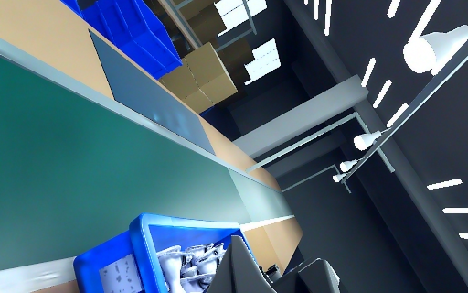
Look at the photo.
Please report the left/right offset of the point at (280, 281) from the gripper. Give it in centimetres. 3 cm to the right
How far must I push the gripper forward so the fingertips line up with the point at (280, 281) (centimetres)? roughly 8 cm
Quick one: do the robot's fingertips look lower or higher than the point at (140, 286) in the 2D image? higher
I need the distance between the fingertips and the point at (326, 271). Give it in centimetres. roughly 10 cm
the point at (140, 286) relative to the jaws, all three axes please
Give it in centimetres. 14 cm to the left, 32 cm down, 27 cm forward
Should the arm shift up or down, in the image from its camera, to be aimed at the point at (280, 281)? down
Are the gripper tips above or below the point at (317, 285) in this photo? above
